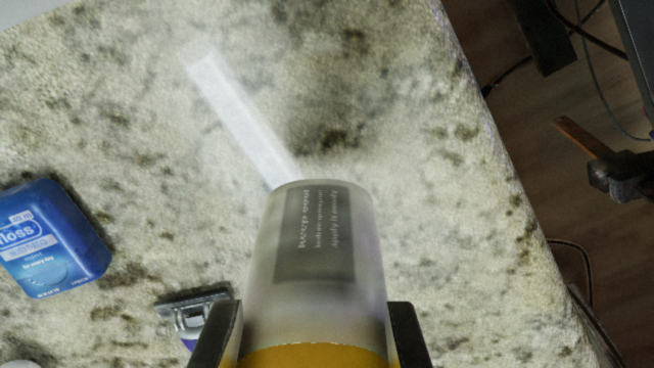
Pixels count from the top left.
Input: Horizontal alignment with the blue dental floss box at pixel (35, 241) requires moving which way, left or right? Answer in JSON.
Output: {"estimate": "left"}
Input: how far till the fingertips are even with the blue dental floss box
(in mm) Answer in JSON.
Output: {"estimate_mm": 91}
